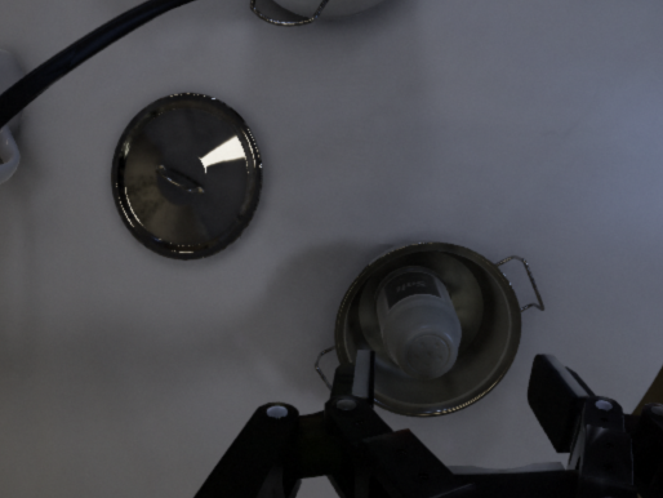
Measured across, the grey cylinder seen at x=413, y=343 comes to 3.7cm.
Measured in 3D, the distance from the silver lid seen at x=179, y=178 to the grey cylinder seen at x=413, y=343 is 16.4cm.
